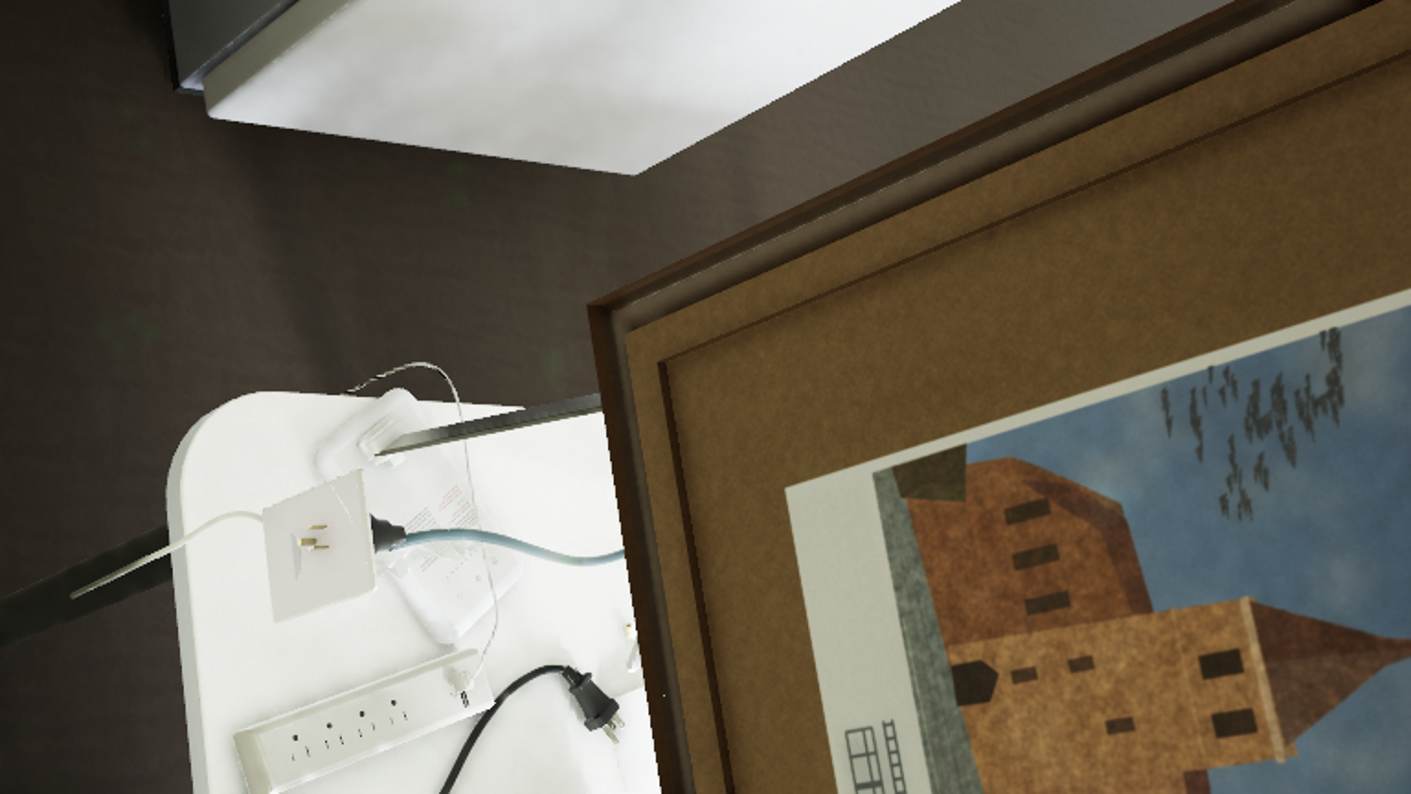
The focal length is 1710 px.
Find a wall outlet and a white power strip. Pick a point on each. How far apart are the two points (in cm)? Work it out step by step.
Wall outlet: at (355, 561), depth ~ 101.7 cm
White power strip: at (337, 725), depth ~ 122.9 cm
Gap across the image ~ 14.9 cm
Depth gap = 122.9 - 101.7 = 21.2 cm
Distance = sqrt(gap across the image**2 + depth gap**2) = sqrt(14.9**2 + 21.2**2) = 25.9 cm
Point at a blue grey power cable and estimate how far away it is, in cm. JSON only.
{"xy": [399, 557], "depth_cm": 113.1}
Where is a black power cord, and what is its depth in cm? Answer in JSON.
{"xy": [605, 706], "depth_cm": 141.5}
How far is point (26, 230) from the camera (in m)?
1.994
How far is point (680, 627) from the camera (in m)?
0.832
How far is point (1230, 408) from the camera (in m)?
0.635
